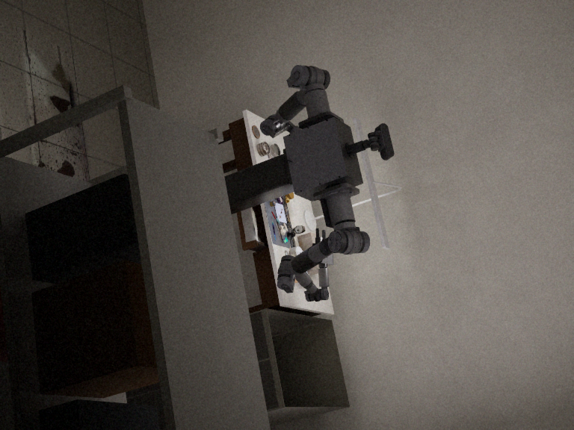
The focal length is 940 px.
1. From the camera, how far is the grey work mat at (x=279, y=242)? Measure in cm. No need to be exact. Say it as you would aloud.
Four hundred fifty-eight centimetres.
2. Kindly provide the distance between the grey work mat at (x=279, y=242) and the spot at pixel (x=173, y=56). Measure in cm. No need to be exact. Say it as you would aloud.
One hundred ninety-one centimetres.
3. which of the spot at pixel (x=355, y=45) and the spot at pixel (x=524, y=312) does the camera see from farther away
The spot at pixel (x=355, y=45).
